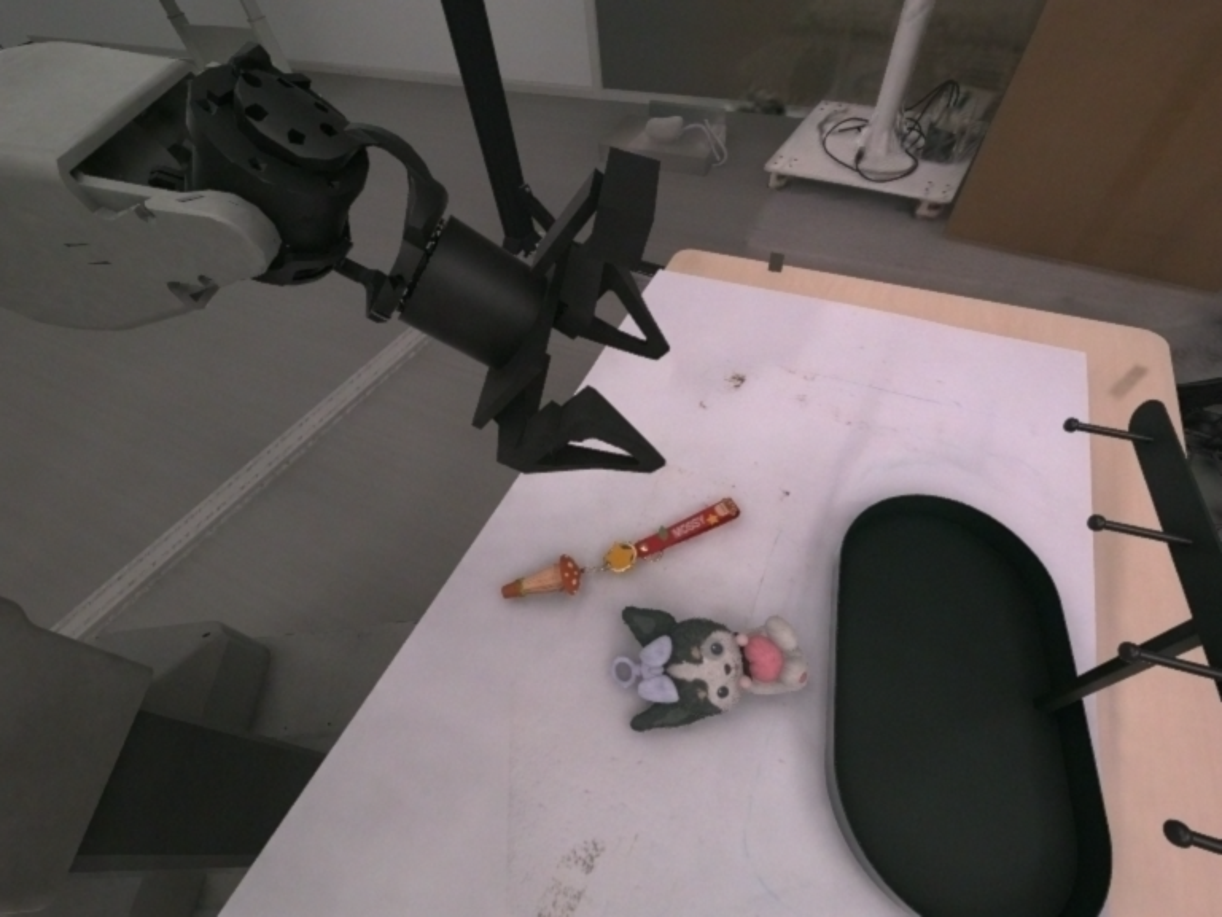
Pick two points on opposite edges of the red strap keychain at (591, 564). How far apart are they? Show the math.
Physical size ≈ 21.9 cm
Edge pixels: (508, 598), (737, 506)
Apparent size = √((737 − 508)² + (598 − 506)²) = 247 px
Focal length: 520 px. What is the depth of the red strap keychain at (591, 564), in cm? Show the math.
Distance from the camera = focal length × physical size ÷ apparent size = 520 × 21.9 ÷ 247 = 46.1 cm
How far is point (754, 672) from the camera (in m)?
0.363
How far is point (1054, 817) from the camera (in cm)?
33.5
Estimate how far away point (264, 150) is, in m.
0.197
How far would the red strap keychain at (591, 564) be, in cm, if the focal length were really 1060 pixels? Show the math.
Distance from the camera = focal length × physical size ÷ apparent size = 1060 × 21.9 ÷ 247 = 94.0 cm
